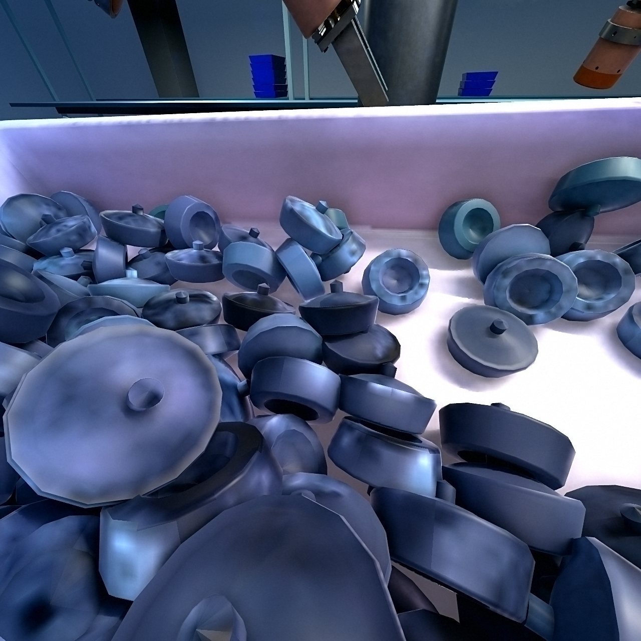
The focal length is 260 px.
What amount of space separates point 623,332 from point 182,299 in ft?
0.545

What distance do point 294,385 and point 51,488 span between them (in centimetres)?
4.2

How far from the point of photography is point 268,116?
4.52 inches

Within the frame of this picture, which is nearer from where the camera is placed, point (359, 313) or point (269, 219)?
point (359, 313)

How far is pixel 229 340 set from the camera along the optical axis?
0.083 metres

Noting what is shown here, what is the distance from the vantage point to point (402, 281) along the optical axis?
4.27 inches

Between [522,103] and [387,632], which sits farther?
[522,103]

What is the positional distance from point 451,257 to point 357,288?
0.177 ft

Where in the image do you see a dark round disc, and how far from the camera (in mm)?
(575, 189), 100 mm

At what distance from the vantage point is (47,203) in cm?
13.6

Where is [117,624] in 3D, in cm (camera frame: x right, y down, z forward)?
(-2.6, 3.9, 3.3)

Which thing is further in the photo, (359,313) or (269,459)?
(359,313)

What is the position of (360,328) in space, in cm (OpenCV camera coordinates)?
(1.3, 0.3, 8.3)

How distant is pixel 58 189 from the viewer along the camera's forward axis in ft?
0.521

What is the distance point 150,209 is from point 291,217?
11.8 cm

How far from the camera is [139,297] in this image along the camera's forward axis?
0.336 ft

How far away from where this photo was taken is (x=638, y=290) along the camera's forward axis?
0.112 meters

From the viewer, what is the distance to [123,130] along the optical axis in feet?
0.418
